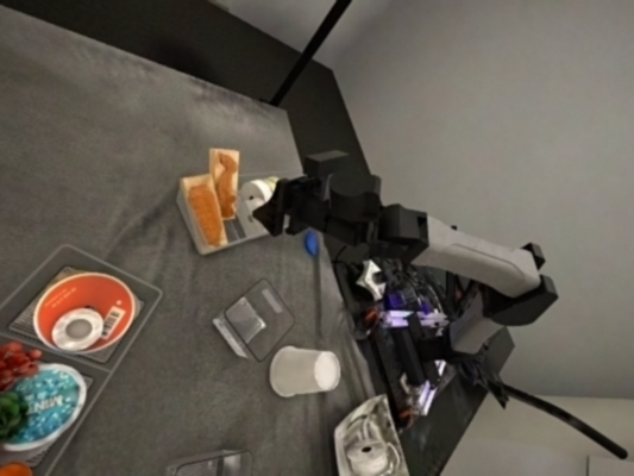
Query: Can you see whether the light blue round tub at 64,389 or pixel 300,290 is farther from the camera?
1. the light blue round tub at 64,389 2. pixel 300,290
Result: 2
Query: What's the range from the camera to the white cup at 287,369?
1. 229mm 2. 333mm 3. 704mm 4. 484mm
Result: 4
Query: I need to know if pixel 187,315 is closer than 600mm to the camera.
1. No 2. Yes
Result: 2
Query: camera to pixel 288,462 distance pls
1. 305mm 2. 749mm 3. 195mm 4. 478mm
Result: 4
Query: Along the viewing direction, how far away is pixel 145,223?
1. 456mm 2. 2475mm 3. 1409mm 4. 802mm
Result: 1
Query: Pixel 281,375 is how far from the camera?
1. 490mm 2. 825mm
Result: 1
